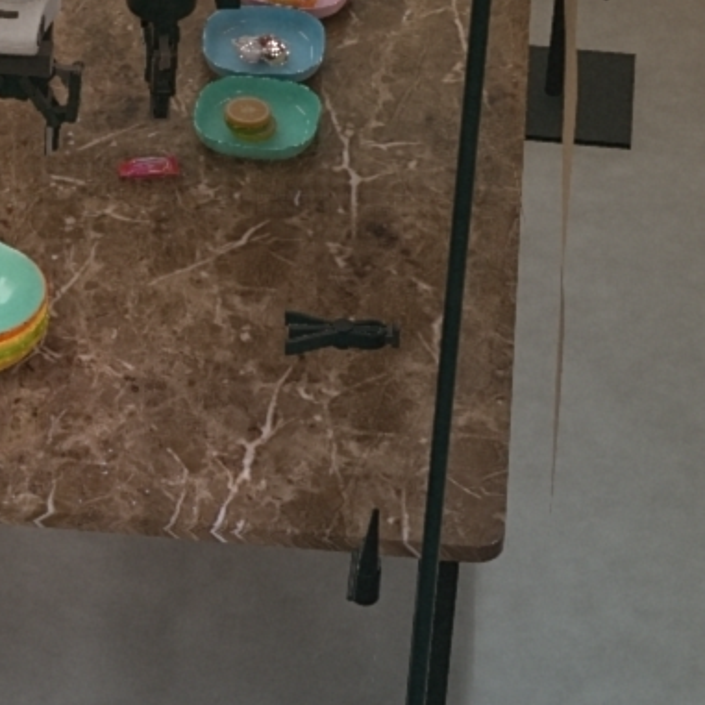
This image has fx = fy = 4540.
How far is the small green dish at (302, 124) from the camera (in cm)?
490.6
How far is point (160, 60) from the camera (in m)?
4.70
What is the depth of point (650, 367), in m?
5.78
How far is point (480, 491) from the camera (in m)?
4.42
